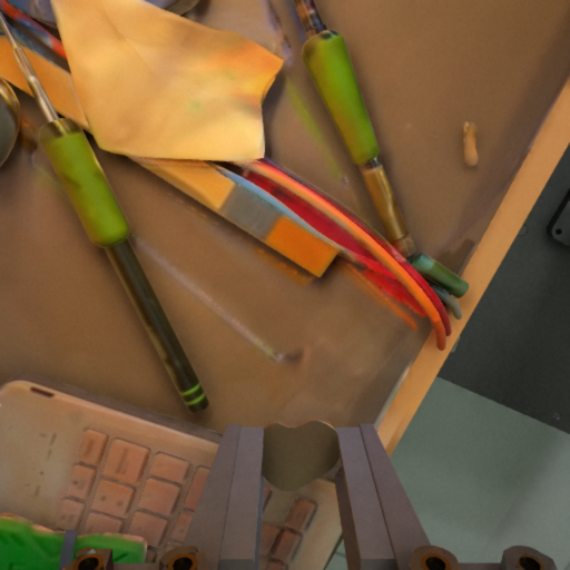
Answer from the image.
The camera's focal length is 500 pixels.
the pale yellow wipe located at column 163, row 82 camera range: 0.158 meters
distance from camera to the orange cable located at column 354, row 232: 0.167 meters
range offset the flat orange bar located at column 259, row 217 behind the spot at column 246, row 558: 0.064 meters
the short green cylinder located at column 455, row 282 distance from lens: 0.181 meters
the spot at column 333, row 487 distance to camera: 0.203 meters
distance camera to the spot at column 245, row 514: 0.125 meters
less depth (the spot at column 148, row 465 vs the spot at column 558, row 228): the spot at column 148, row 465
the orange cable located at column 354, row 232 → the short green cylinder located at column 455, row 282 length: 0.045 meters
